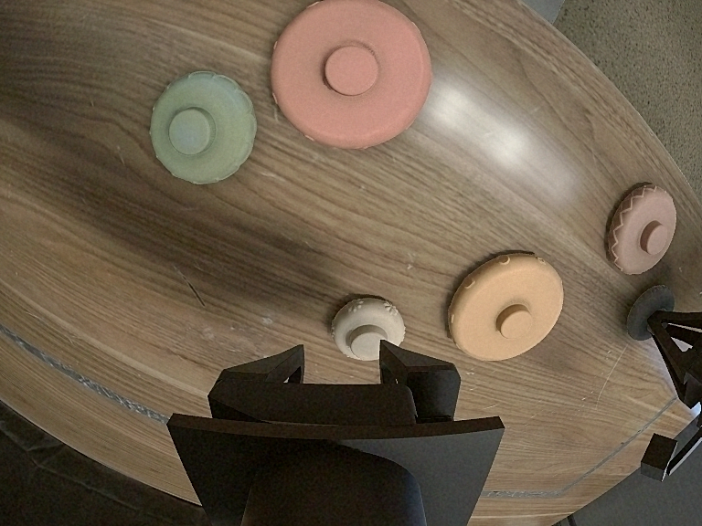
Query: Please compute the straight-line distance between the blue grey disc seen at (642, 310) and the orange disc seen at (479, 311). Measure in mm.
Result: 173 mm
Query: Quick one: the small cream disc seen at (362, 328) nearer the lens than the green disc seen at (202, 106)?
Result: nope
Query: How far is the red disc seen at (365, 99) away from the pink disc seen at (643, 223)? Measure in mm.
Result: 221 mm
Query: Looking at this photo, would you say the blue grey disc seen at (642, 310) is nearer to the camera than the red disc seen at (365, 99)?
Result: nope
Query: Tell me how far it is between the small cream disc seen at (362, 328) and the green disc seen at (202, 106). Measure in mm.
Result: 169 mm
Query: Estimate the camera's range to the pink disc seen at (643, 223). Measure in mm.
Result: 195 mm
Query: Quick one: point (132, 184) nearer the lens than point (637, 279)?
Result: yep
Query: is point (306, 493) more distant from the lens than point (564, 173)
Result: nope
